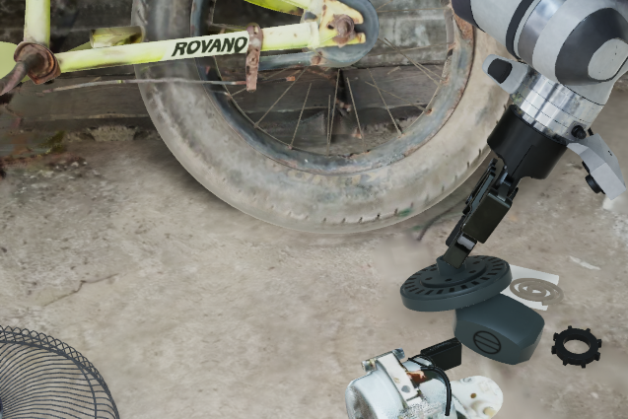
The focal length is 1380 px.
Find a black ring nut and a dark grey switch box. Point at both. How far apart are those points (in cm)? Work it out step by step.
Black ring nut: at (562, 337), depth ≈ 145.8 cm
Dark grey switch box: at (500, 319), depth ≈ 142.1 cm
Difference across the image ≈ 7.3 cm
Depth difference = 145.8 - 142.1 = 3.7 cm
Distance = sqrt(difference across the image^2 + depth difference^2) = sqrt(7.3^2 + 3.7^2) = 8.2 cm
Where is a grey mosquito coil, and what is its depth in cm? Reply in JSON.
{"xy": [541, 285], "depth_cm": 149.6}
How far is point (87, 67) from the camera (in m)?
1.526
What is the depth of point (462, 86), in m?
1.621
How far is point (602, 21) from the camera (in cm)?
128.7
